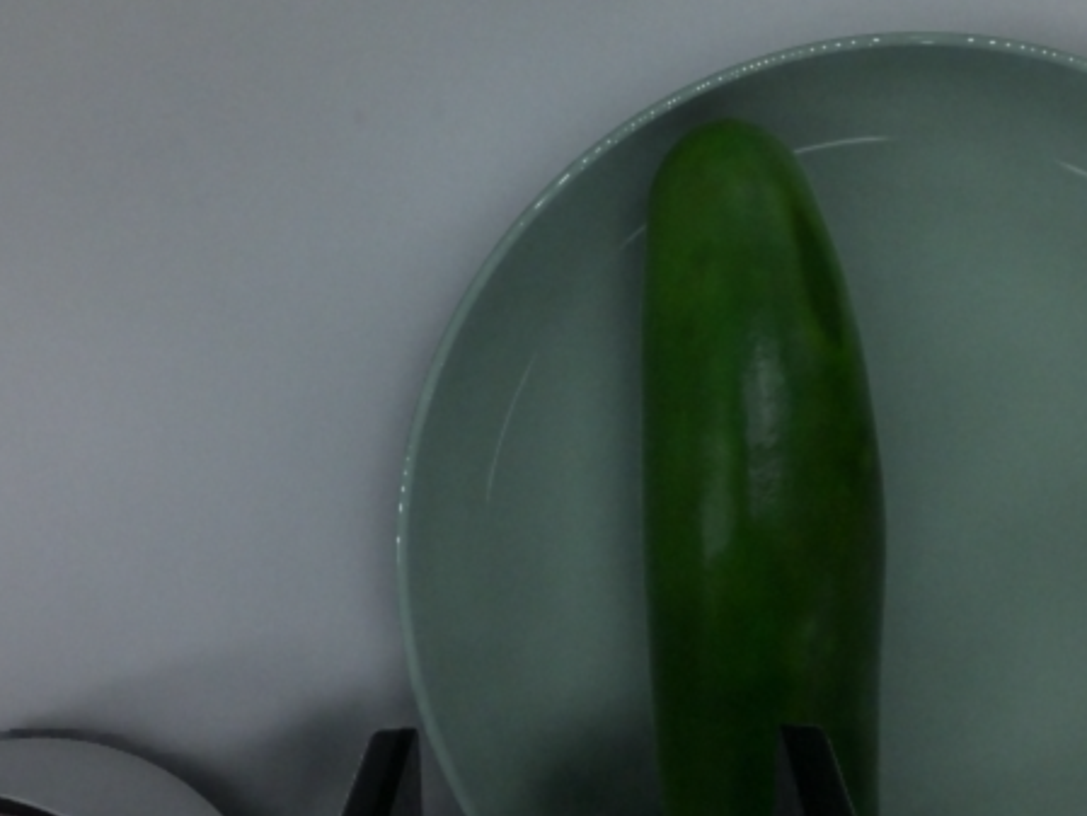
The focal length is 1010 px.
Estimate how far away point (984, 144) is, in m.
0.210
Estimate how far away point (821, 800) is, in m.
0.129
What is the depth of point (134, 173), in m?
0.222
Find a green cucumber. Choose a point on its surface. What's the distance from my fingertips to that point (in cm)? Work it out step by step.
Where the fingertips would meet: pixel (598, 767), depth ≈ 15.4 cm
Green cucumber: pixel (790, 548), depth ≈ 17.4 cm
Forward = object depth − fingertip depth = 17.4 − 15.4 = 2.0 cm
Right of the fingertips ≈ 3.3 cm
Down from the fingertips ≈ -2.9 cm
Distance = √(forward² + right² + down²) = √(2.0² + 3.3² + (-2.9)²) = 4.8 cm
